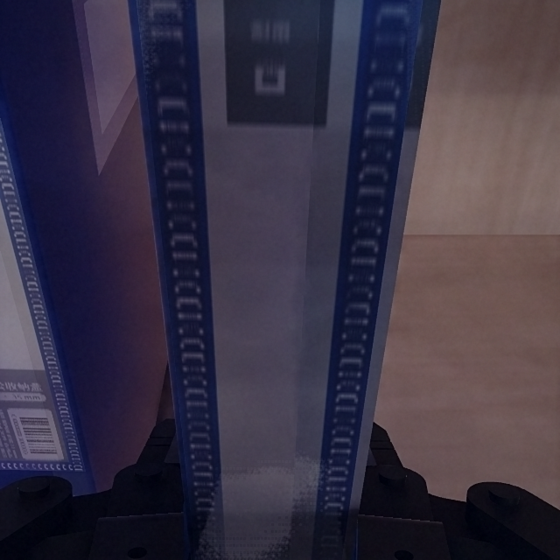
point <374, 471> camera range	113 mm
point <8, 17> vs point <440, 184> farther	point <440, 184>
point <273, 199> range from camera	62 mm
